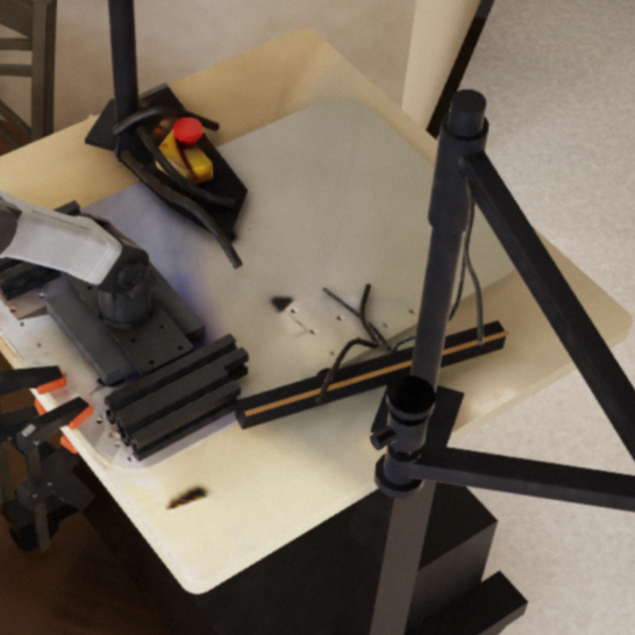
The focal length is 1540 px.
Input: Estimate how far from the lens the point at [506, 195] is. Use m.
Output: Roughly 1.43 meters.
Input: Of the point at [190, 177] and the point at [475, 134], which lies nearer to the camera?
Output: The point at [475, 134].
Input: I need to know if the point at [442, 256] is closer than 3 meters to the camera. Answer yes or no.
Output: Yes.
Input: Say which is more distant from the camera: the point at [9, 522] or the point at [462, 141].
Output: The point at [9, 522].
